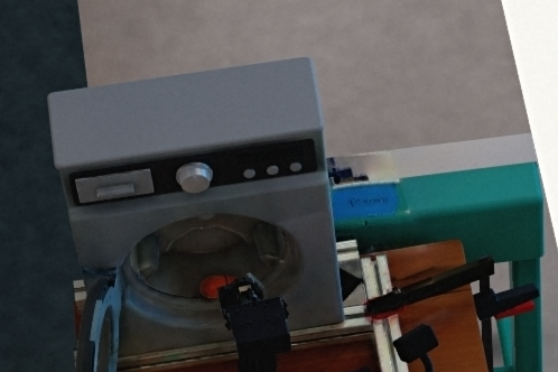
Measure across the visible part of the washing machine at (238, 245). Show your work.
Actual span: about 35.9 cm
Endpoints: (79, 263), (334, 235)
Apparent span = sqrt((334 - 79)^2 + (263 - 235)^2) = 257 px
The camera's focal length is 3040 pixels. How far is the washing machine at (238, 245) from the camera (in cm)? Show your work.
Distance = focal length * actual span / apparent span = 3040 * 35.9 / 257 = 424.7 cm
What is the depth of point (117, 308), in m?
4.29
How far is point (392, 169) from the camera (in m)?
4.63
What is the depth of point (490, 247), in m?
4.67
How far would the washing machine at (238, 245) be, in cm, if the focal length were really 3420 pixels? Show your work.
Distance = focal length * actual span / apparent span = 3420 * 35.9 / 257 = 477.7 cm
